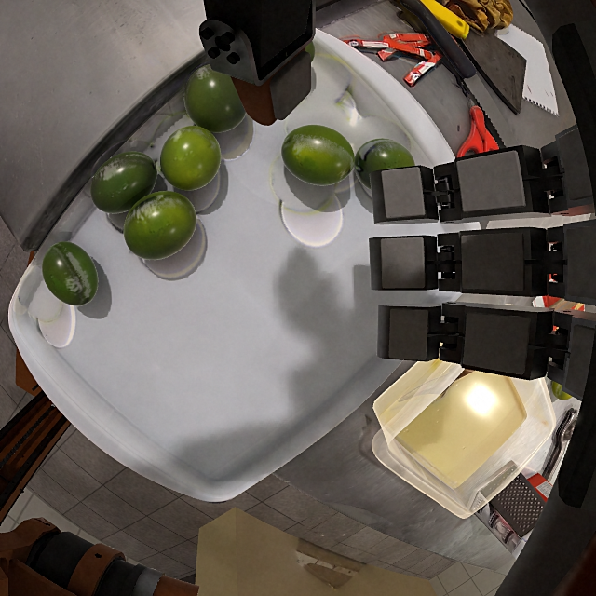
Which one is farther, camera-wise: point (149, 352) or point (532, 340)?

Point (149, 352).

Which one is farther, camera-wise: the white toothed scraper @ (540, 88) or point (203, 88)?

The white toothed scraper @ (540, 88).

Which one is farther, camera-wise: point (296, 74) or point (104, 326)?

Point (104, 326).

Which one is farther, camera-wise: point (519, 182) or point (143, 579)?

Point (143, 579).

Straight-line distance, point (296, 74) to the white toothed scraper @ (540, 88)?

~441 millimeters.

